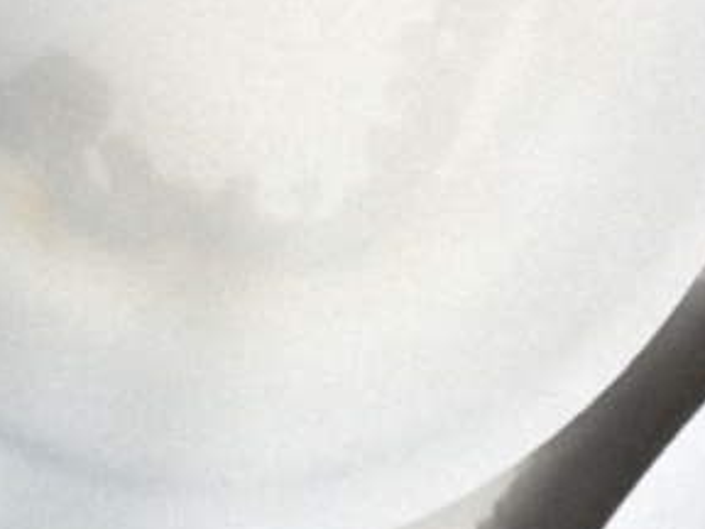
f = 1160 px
| pixel (331, 275) depth | 169 millimetres. |
| pixel (336, 415) range from camera | 164 millimetres. |
| proximity winner pixel (351, 69) vs pixel (583, 486) | Pixel (351, 69). |
| distance camera to pixel (659, 287) | 173 millimetres. |
| distance camera to pixel (640, 30) | 169 millimetres. |
| camera range to pixel (143, 491) | 145 millimetres. |
| dist pixel (143, 491) to pixel (659, 287) | 81 millimetres. |
| pixel (336, 415) distance from pixel (331, 275) | 20 millimetres. |
